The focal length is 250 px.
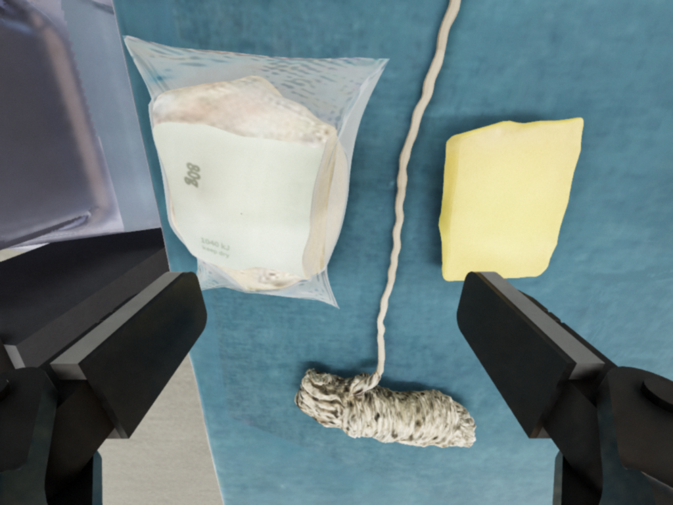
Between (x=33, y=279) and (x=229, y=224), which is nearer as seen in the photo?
(x=229, y=224)

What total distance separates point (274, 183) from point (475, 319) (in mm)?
97

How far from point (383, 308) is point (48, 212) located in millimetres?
343

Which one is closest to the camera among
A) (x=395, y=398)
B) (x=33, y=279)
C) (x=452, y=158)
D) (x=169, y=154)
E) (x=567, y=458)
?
(x=567, y=458)

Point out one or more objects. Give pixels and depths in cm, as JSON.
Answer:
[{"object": "yellow block", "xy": [491, 164], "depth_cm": 13.5}, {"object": "beige cord", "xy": [384, 302], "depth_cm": 20.1}]

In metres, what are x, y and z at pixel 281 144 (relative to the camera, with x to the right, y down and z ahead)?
(-0.024, -0.048, 0.113)

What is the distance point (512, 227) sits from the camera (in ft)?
0.49

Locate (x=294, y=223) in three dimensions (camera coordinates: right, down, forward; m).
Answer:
(-0.021, -0.014, 0.127)

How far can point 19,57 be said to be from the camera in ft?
0.73

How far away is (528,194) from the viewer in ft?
0.47

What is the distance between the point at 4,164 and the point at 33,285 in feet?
0.49

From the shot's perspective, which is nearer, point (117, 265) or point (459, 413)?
point (459, 413)

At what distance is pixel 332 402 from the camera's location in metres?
0.22

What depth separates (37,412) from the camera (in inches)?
1.41

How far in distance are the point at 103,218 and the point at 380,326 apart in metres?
0.37

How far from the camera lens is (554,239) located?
0.15 meters

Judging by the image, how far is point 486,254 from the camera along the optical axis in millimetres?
159

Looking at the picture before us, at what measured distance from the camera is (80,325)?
0.28 meters
